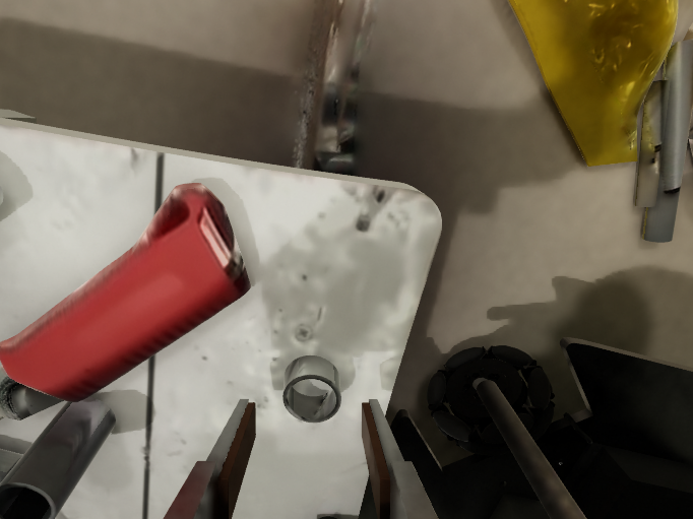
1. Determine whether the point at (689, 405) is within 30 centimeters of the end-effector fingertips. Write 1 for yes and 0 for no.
0
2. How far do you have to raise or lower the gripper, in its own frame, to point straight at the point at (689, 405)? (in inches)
down: 3.9 inches
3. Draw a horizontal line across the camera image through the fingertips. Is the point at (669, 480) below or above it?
below
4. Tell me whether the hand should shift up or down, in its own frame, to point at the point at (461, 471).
down
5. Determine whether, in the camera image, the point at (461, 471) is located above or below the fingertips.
below
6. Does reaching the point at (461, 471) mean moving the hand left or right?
right
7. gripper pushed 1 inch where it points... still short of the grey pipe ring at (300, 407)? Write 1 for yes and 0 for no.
0
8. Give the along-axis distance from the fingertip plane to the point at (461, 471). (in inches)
9.0 inches
